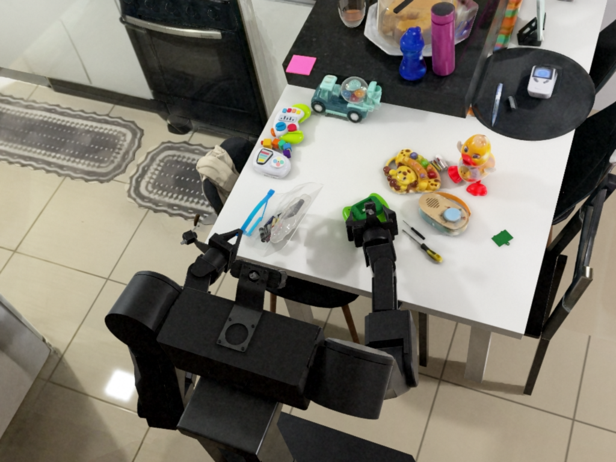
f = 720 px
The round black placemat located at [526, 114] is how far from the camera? 2.06 m, roughly.
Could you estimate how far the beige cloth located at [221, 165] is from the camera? Roughly 2.09 m.
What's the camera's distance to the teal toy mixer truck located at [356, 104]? Roughly 2.10 m.
